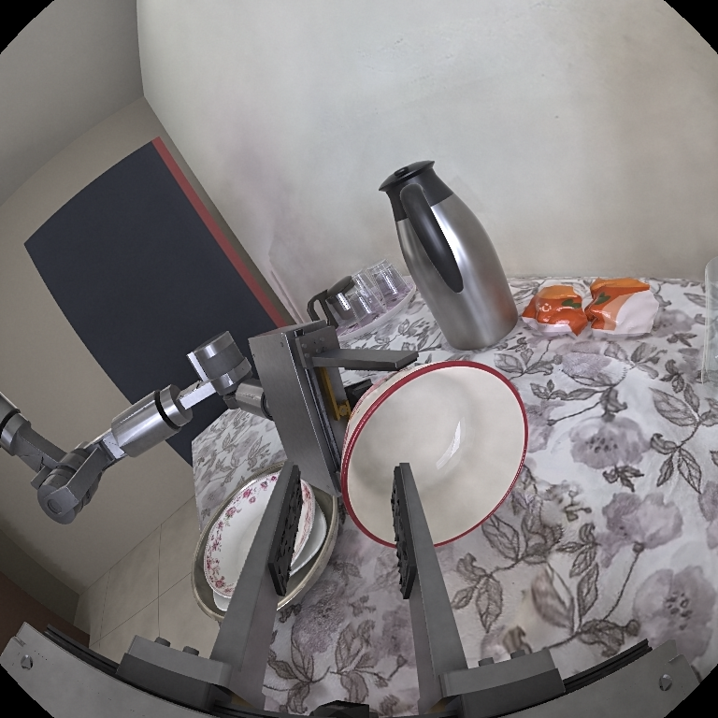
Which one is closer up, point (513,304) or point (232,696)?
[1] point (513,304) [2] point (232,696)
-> [2] point (232,696)
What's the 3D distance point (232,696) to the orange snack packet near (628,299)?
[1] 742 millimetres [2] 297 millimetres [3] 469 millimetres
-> [3] 469 millimetres
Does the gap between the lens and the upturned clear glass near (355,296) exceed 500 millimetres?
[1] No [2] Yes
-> [2] Yes
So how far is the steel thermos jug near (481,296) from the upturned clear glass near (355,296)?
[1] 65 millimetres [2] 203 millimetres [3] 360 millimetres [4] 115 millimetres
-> [3] 360 millimetres
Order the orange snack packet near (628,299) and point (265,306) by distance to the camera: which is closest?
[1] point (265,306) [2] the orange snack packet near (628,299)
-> [2] the orange snack packet near (628,299)
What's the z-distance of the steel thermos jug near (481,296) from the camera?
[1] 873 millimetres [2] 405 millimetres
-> [2] 405 millimetres
